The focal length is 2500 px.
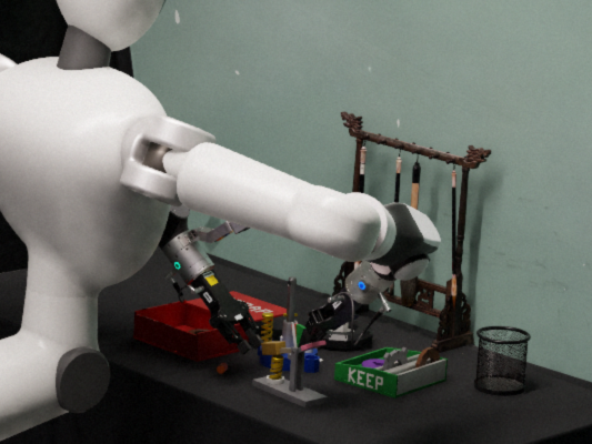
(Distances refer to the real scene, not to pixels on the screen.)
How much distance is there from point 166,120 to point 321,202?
0.296 m

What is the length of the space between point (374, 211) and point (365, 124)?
106.2cm

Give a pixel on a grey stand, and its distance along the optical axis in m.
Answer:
[304,395], 4.066 m

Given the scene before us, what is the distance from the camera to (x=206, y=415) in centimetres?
406.3

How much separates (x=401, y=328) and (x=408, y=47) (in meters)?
0.506

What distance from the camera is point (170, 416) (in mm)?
4128

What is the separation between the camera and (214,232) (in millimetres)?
4109

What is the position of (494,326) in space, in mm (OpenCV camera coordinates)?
(335, 177, 4214)

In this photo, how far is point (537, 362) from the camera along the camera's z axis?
4339mm

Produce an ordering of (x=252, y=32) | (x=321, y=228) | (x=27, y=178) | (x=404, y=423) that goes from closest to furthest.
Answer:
(x=321, y=228)
(x=27, y=178)
(x=404, y=423)
(x=252, y=32)

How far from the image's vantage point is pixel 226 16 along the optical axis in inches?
188.51

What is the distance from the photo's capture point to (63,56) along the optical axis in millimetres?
3792

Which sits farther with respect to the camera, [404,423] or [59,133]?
[404,423]

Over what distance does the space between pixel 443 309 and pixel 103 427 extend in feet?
2.059

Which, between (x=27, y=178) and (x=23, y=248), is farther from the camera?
(x=23, y=248)

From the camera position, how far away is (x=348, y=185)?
4614mm

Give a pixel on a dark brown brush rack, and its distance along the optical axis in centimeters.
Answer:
(447,340), 437.9 centimeters

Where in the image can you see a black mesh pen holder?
[511,383]

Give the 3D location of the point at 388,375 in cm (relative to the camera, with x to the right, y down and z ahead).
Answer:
(15.2, 25.3, 411.4)

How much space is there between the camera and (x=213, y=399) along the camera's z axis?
13.332 ft

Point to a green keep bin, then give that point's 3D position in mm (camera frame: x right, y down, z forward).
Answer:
(360, 377), at (107, 259, 4153)
